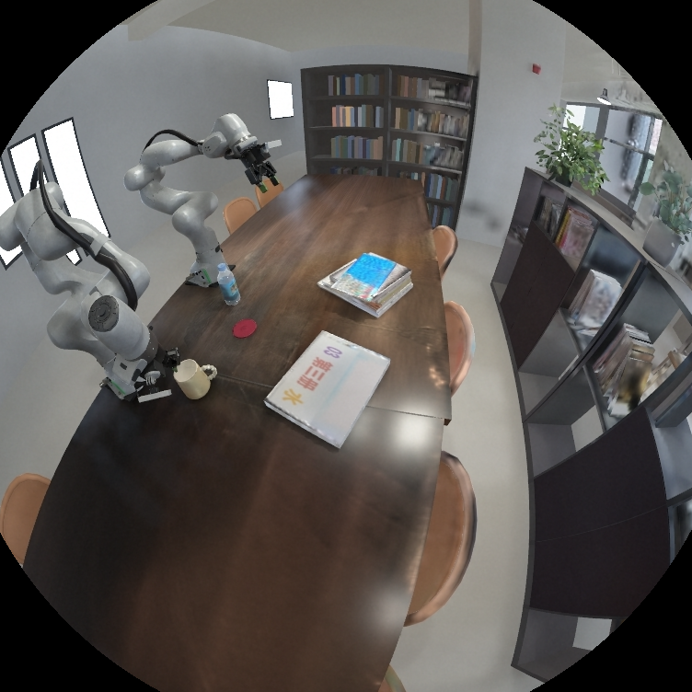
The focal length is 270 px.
Depth-wise, of the clear water bottle at 223,280 and the beige cup at 188,382, the nearer is the beige cup.
From where the picture was taken, the white book at 320,406 is about 68 cm away.
Judging by eye, the blue magazine at 376,268 is 99 cm from the camera.
How much farther the surface at 363,382 is than the surface at 464,555 from the camera: 31 cm.
The surface at 132,280 lies at roughly 41 cm from the camera.
When the surface at 162,395 and the surface at 259,176 are compared by distance to the camera, the closer is the surface at 162,395.
The surface at 145,181 has a depth from the camera of 74 cm.
